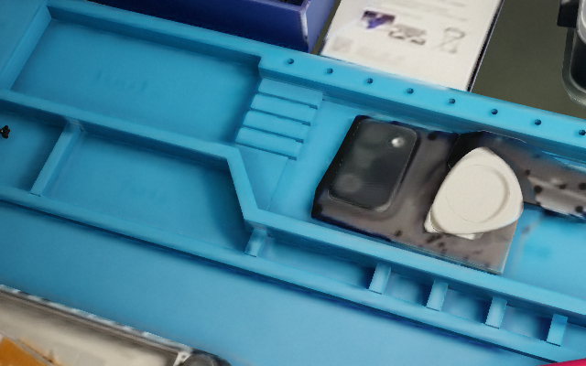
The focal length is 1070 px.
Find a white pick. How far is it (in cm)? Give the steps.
Position in the image: (493, 189)
Edges: (444, 233), (510, 167)
Apparent size = sqrt((510 - 444)^2 + (233 - 167)^2) = 93 px
Real size: about 3.2 cm
Depth = focal length * real size / apparent size = 1070 * 3.2 / 93 = 36.8 cm
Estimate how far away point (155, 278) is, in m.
0.36
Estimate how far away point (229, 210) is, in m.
0.37
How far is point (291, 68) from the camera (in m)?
0.39
